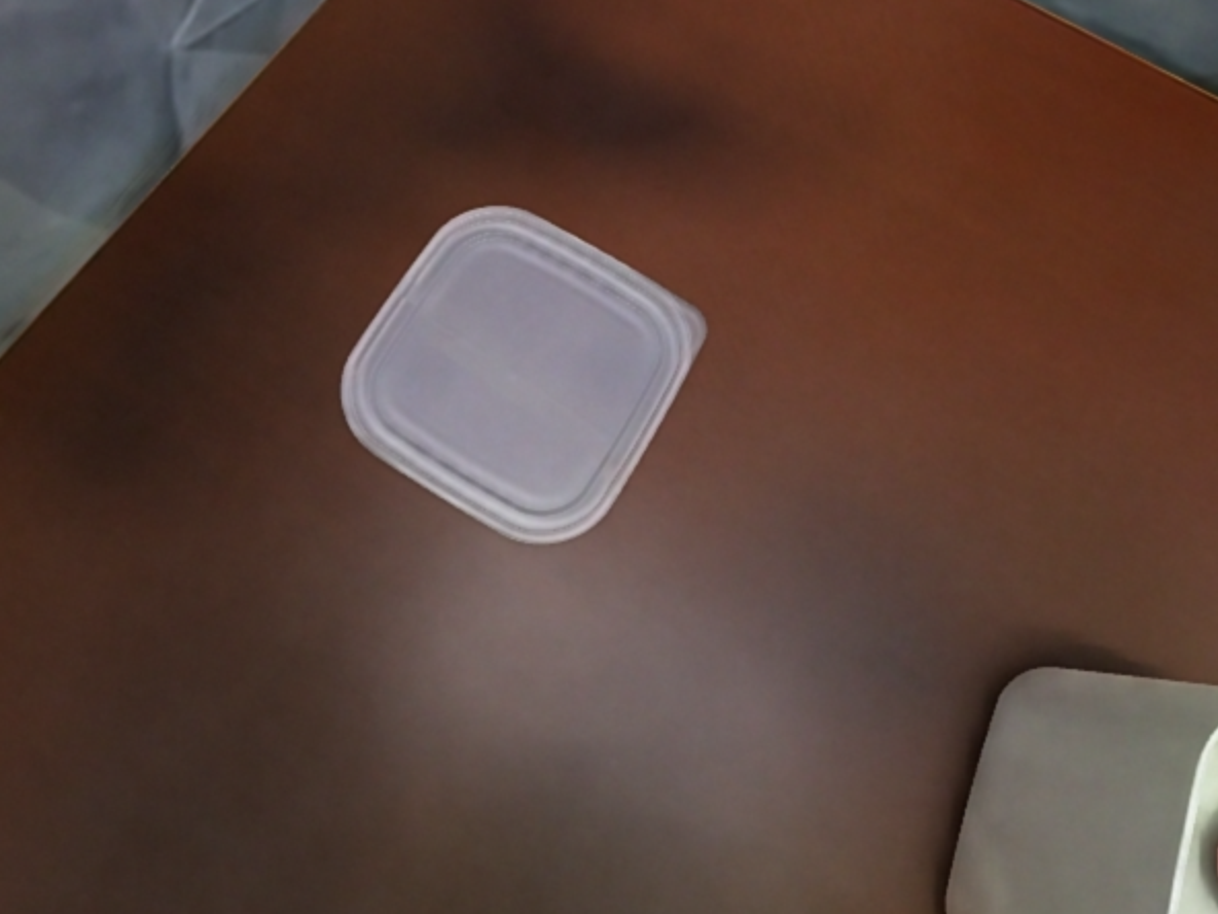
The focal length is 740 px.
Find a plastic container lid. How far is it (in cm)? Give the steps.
Position in the image: (476, 379)
Endpoints: (391, 295), (645, 448)
Size in pixels = √((645 - 391)² + (448 - 295)²) = 297 px
Actual size ≈ 11.6 cm
Depth = focal length · actual size / size in pixels = 740 · 11.6 / 297 = 28.9 cm
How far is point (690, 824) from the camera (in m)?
0.25
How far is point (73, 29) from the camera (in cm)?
28.0
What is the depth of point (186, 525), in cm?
27.4
